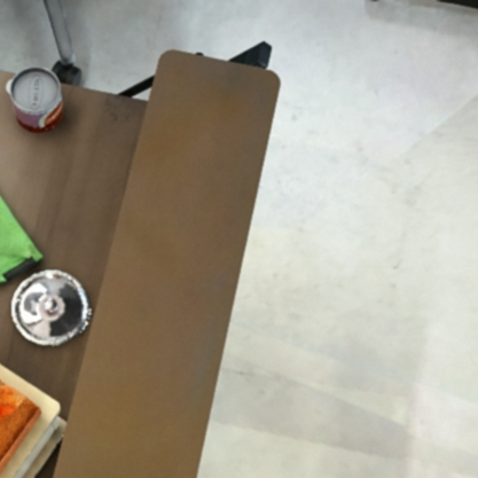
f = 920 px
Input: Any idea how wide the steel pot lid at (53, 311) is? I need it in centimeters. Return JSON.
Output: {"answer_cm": 9.8}
